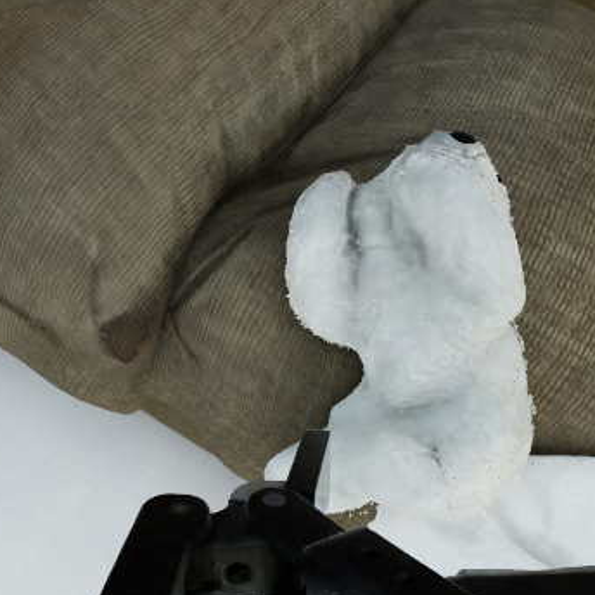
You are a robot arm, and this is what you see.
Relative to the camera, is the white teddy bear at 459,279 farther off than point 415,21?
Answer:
nope
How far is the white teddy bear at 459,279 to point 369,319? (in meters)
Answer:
0.051
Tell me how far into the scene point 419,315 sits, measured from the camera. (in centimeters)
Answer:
22.1
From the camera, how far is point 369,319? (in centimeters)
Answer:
24.1
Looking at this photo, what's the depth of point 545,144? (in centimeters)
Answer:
29.8
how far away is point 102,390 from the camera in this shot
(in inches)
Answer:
13.8
